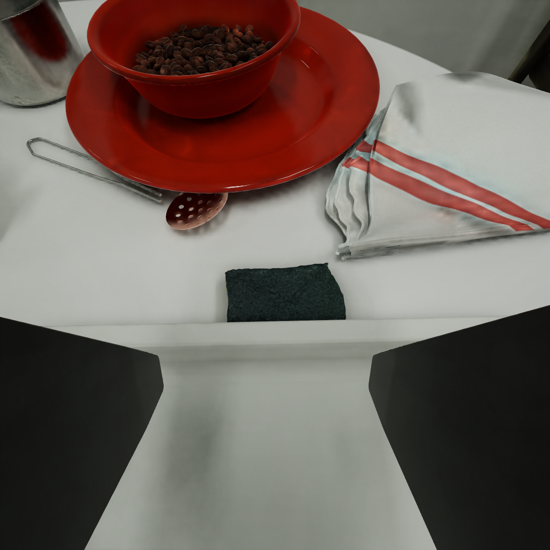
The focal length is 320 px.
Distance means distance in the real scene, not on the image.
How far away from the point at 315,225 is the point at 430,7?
1.167 m

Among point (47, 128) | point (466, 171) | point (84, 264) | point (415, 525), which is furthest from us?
point (47, 128)

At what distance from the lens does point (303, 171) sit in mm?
218

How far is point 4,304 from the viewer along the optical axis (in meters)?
0.203

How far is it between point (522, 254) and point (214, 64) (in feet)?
0.859

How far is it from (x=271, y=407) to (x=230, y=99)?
222 millimetres

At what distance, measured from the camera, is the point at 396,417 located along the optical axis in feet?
0.233

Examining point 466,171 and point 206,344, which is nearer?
point 206,344

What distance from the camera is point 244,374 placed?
0.176m

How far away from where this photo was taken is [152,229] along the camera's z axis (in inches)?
8.99

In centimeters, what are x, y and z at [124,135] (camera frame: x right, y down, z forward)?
(-11.5, -10.7, 24.8)

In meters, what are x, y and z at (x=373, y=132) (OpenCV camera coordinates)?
(0.068, -0.098, 0.223)

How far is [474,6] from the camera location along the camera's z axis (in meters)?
0.974

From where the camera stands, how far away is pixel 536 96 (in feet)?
0.720

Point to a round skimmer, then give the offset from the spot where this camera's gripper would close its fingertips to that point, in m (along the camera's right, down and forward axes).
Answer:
(173, 222), offset (-0.068, -0.063, 0.136)

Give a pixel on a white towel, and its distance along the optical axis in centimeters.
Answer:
(394, 199), 19.7 centimeters

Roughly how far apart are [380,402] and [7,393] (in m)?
0.075

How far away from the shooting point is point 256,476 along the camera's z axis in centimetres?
15.4

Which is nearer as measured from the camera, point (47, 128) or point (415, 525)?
point (415, 525)
